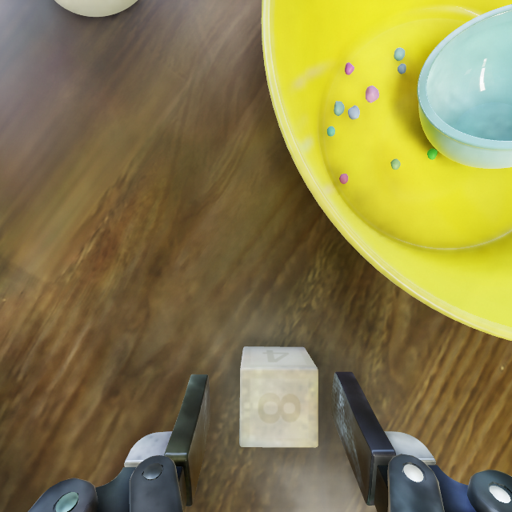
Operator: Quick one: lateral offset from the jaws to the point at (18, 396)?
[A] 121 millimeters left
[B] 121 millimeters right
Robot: A
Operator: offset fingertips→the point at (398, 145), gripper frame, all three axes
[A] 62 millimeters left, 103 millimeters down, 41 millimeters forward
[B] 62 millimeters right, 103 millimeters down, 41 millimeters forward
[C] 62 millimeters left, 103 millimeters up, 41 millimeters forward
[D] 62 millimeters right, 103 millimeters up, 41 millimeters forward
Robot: D
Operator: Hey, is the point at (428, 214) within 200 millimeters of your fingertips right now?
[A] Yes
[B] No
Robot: A
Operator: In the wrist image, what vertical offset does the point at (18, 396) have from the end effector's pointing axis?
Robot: 13 millimeters down
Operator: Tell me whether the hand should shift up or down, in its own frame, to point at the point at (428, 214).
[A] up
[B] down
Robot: A
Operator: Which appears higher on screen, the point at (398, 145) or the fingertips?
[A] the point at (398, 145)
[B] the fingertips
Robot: A
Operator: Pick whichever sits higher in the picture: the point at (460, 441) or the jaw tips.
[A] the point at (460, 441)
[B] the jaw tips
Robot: B
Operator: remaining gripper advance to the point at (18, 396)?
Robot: 9 millimeters
